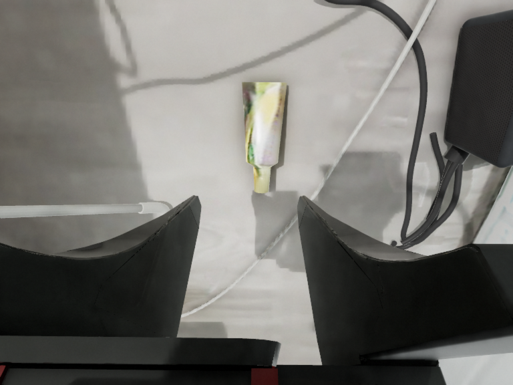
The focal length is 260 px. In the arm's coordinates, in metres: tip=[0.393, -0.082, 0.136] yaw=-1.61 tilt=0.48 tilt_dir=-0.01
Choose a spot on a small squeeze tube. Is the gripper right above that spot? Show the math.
Small squeeze tube: pixel (264, 144)
Where the gripper would land: (252, 156)
Offset right in the image ≈ 0.009 m
Offset up in the image ≈ 0.009 m
Image right, in the arm's axes = (cos(yaw), sin(yaw)) = (cos(-1.61), sin(-1.61)) = (-0.039, -0.999)
Image up, in the arm's axes = (-sin(yaw), cos(yaw)) = (0.999, -0.039)
Move = offset right × image right + offset up × image up = 0.009 × (-0.039, -0.999) + 0.009 × (0.999, -0.039) = (0.009, -0.009) m
New position = tip + move = (0.393, -0.082) + (0.009, -0.009) = (0.402, -0.091) m
Distance to move = √(0.009² + (-0.009)²) = 0.013 m
Lined up (within 0.02 m)? 0.013 < 0.02, so yes
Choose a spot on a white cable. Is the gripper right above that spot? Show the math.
White cable: pixel (404, 53)
Where the gripper would land: (252, 156)
Offset right in the image ≈ 0.100 m
Offset up in the image ≈ 0.068 m
Image right, in the arm's axes = (cos(yaw), sin(yaw)) = (cos(-1.61), sin(-1.61)) = (-0.039, -0.999)
Image up, in the arm's axes = (-sin(yaw), cos(yaw)) = (0.999, -0.039)
Move = offset right × image right + offset up × image up = 0.100 × (-0.039, -0.999) + 0.068 × (0.999, -0.039) = (0.064, -0.103) m
New position = tip + move = (0.393, -0.082) + (0.064, -0.103) = (0.457, -0.185) m
Distance to move = √(0.064² + (-0.103)²) = 0.121 m
Lined up (within 0.02 m)? 0.121 ≥ 0.02, so no
